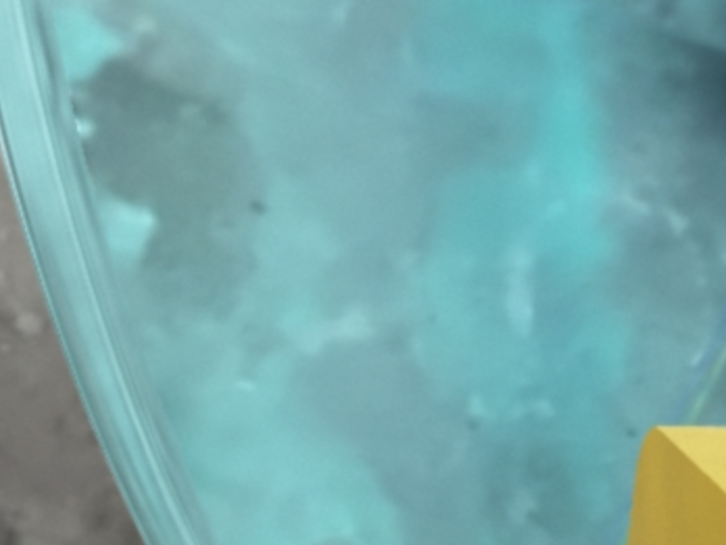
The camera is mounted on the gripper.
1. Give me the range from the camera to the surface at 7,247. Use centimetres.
I'd say 62.1 centimetres.
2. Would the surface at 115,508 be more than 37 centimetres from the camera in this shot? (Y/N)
Y
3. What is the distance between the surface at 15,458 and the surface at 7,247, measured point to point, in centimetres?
Around 7.7 centimetres.
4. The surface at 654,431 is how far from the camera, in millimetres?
Approximately 75 millimetres.
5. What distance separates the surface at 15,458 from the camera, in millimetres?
Estimated at 637 millimetres.
